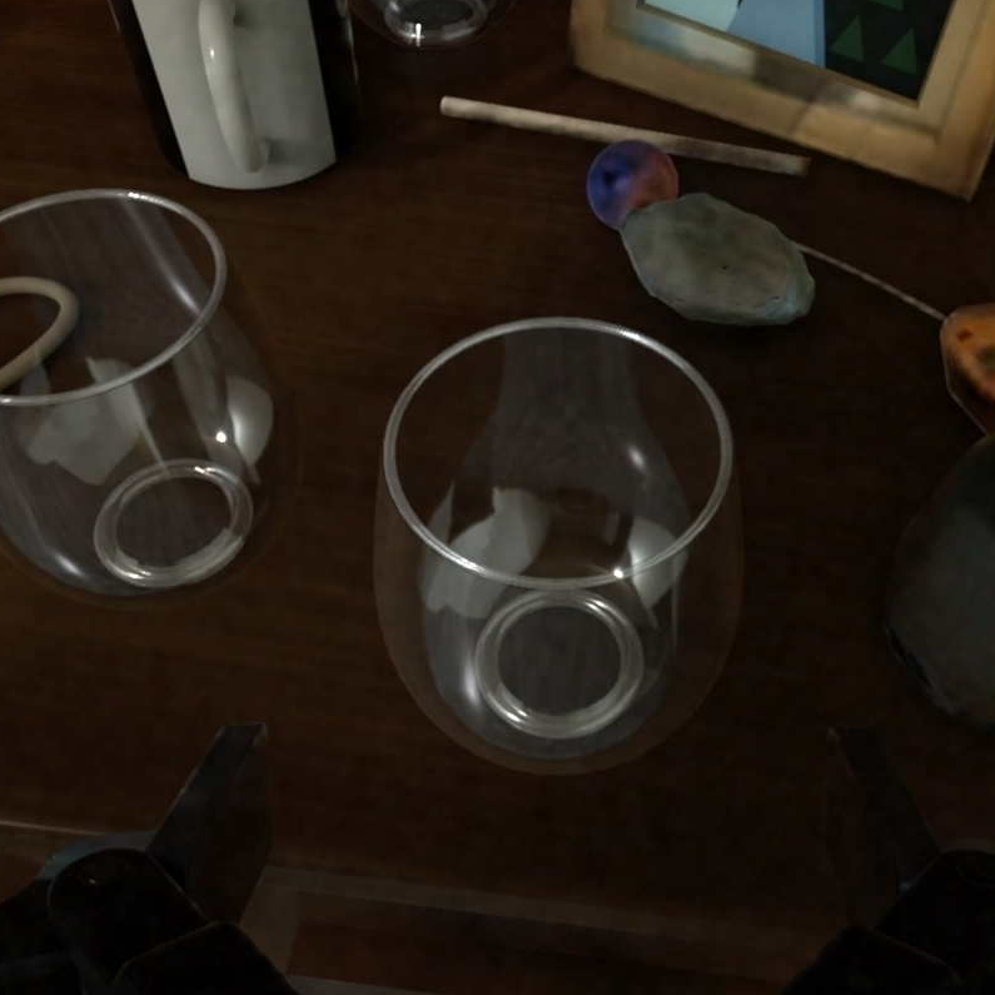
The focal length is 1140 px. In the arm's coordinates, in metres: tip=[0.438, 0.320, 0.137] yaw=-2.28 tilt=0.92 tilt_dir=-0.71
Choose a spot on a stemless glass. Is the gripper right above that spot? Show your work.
Stemless glass: pixel (497, 573)
Spot straight below the gripper: (555, 984)
Gap right in the picture: about -0.010 m
Gap up in the picture: about 0.031 m
Picture right, in the arm's axes = (cos(yaw), sin(yaw)) = (cos(-2.28), sin(-2.28)) = (-0.651, -0.759)
Picture up, in the arm's axes = (-sin(yaw), cos(yaw)) = (0.759, -0.651)
Move = gap right * picture right + gap up * picture up = -0.010 * (-0.651, -0.759) + 0.031 * (0.759, -0.651) = (0.030, -0.013) m
New position = tip + move = (0.438, 0.320) + (0.030, -0.013) = (0.468, 0.307) m
Distance to move = sqrt(0.030^2 + (-0.013)^2) = 0.033 m
Lined up (within 0.02 m)? 0.033 >= 0.02, so no
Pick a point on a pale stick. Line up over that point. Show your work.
Pale stick: pixel (573, 128)
Spot straight below the gripper: (555, 984)
Gap right in the picture: about 0.006 m
Gap up in the picture: about 0.290 m
Picture right, in the arm's axes = (cos(yaw), sin(yaw)) = (cos(-2.28), sin(-2.28)) = (-0.651, -0.759)
Picture up, in the arm's axes = (-sin(yaw), cos(yaw)) = (0.759, -0.651)
Move = gap right * picture right + gap up * picture up = 0.006 * (-0.651, -0.759) + 0.290 * (0.759, -0.651) = (0.216, -0.193) m
New position = tip + move = (0.438, 0.320) + (0.216, -0.193) = (0.654, 0.127) m
Distance to move = sqrt(0.216^2 + (-0.193)^2) = 0.290 m
Lined up before moving (within 0.02 m)? 0.290 >= 0.02, so no
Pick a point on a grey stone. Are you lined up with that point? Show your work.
Grey stone: pixel (726, 242)
Spot straight below the gripper: (555, 984)
Gap right in the picture: about 0.050 m
Gap up in the picture: about 0.178 m
Picture right, in the arm's axes = (cos(yaw), sin(yaw)) = (cos(-2.28), sin(-2.28)) = (-0.651, -0.759)
Picture up, in the arm's axes = (-sin(yaw), cos(yaw)) = (0.759, -0.651)
Move = gap right * picture right + gap up * picture up = 0.050 * (-0.651, -0.759) + 0.178 * (0.759, -0.651) = (0.103, -0.154) m
New position = tip + move = (0.438, 0.320) + (0.103, -0.154) = (0.541, 0.166) m
Distance to move = sqrt(0.103^2 + (-0.154)^2) = 0.185 m
Lined up (within 0.02 m)? 0.185 >= 0.02, so no
